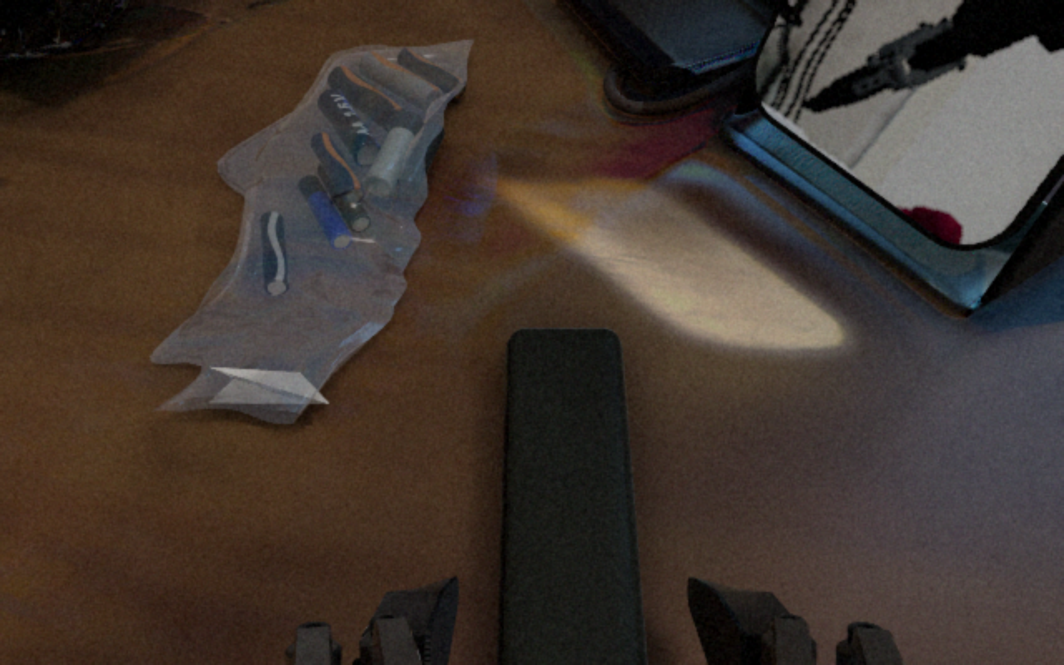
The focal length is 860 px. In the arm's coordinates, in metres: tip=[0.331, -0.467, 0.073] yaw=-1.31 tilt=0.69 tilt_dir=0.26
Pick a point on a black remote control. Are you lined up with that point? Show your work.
Black remote control: at (582, 408)
Spot straight below the gripper: (568, 636)
Error right in the picture ≈ 0.007 m
Error up in the picture ≈ 0.081 m
Picture right, in the arm's axes = (cos(yaw), sin(yaw)) = (cos(-1.31), sin(-1.31)) = (0.258, -0.966)
Picture up, in the arm's axes = (-sin(yaw), cos(yaw)) = (0.966, 0.258)
Move = error right × picture right + error up × picture up = 0.007 × (0.258, -0.966) + 0.081 × (0.966, 0.258) = (0.080, 0.014) m
Goal = tip + move = (0.331, -0.467) + (0.080, 0.014) = (0.411, -0.453) m
Length of the move = √(0.080² + 0.014²) = 0.081 m
Lined up (within 0.02 m)? 0.081 ≥ 0.02, so no
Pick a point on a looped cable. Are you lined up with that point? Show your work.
Looped cable: at (612, 97)
Spot straight below the gripper: (568, 636)
Error right in the picture ≈ 0.029 m
Error up in the picture ≈ 0.281 m
Picture right, in the arm's axes = (cos(yaw), sin(yaw)) = (cos(-1.31), sin(-1.31)) = (0.258, -0.966)
Picture up, in the arm's axes = (-sin(yaw), cos(yaw)) = (0.966, 0.258)
Move = error right × picture right + error up × picture up = 0.029 × (0.258, -0.966) + 0.281 × (0.966, 0.258) = (0.279, 0.044) m
Goal = tip + move = (0.331, -0.467) + (0.279, 0.044) = (0.610, -0.423) m
Length of the move = √(0.279² + 0.044²) = 0.282 m
Lined up (within 0.02 m)? 0.282 ≥ 0.02, so no
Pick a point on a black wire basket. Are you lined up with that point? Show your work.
Black wire basket: at (115, 14)
Spot straight below the gripper: (568, 636)
Error right in the picture ≈ -0.252 m
Error up in the picture ≈ 0.365 m
Picture right, in the arm's axes = (cos(yaw), sin(yaw)) = (cos(-1.31), sin(-1.31)) = (0.258, -0.966)
Picture up, in the arm's axes = (-sin(yaw), cos(yaw)) = (0.966, 0.258)
Move = error right × picture right + error up × picture up = -0.252 × (0.258, -0.966) + 0.365 × (0.966, 0.258) = (0.288, 0.338) m
Goal = tip + move = (0.331, -0.467) + (0.288, 0.338) = (0.619, -0.129) m
Length of the move = √(0.288² + 0.338²) = 0.444 m
Lined up (within 0.02 m)? 0.444 ≥ 0.02, so no
